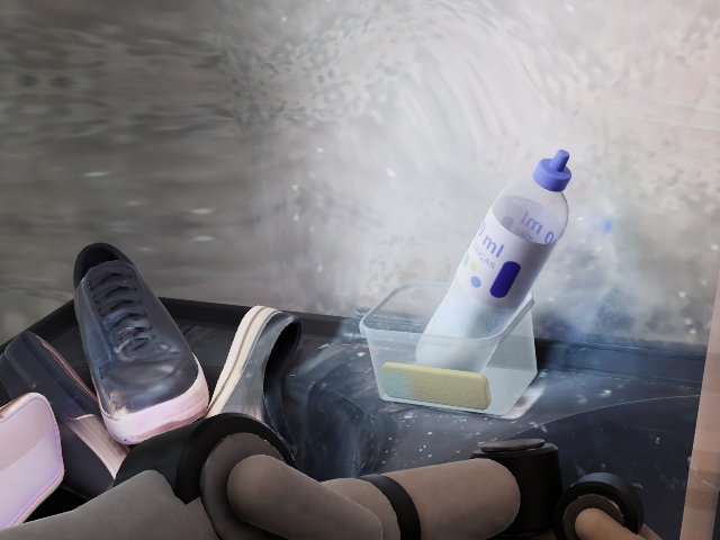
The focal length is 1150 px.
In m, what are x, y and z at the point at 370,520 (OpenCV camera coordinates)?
(0.006, 0.138, 0.637)

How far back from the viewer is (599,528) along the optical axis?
2.514 feet

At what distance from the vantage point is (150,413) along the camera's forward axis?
0.980 meters

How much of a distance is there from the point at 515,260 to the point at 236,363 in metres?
0.288

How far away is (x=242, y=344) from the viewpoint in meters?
1.044

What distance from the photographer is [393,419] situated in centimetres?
97.6

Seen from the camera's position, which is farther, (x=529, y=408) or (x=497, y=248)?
(x=529, y=408)

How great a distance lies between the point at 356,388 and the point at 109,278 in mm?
256

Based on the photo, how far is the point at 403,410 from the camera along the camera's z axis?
0.987m

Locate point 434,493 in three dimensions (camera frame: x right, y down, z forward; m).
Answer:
(0.046, 0.139, 0.716)

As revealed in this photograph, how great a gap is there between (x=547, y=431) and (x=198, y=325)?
1.440ft

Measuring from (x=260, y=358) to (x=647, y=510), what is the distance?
13.97 inches

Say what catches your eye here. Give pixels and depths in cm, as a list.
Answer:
- white bottle (530, 209): 87.2 cm
- black sneaker (153, 398): 98.2 cm

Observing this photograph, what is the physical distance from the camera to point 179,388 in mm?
999

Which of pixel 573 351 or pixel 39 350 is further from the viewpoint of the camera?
pixel 39 350

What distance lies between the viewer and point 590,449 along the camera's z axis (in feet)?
3.058

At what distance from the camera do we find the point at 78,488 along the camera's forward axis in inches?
40.85

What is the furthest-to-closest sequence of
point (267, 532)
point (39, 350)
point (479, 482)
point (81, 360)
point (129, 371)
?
point (81, 360) → point (39, 350) → point (129, 371) → point (479, 482) → point (267, 532)
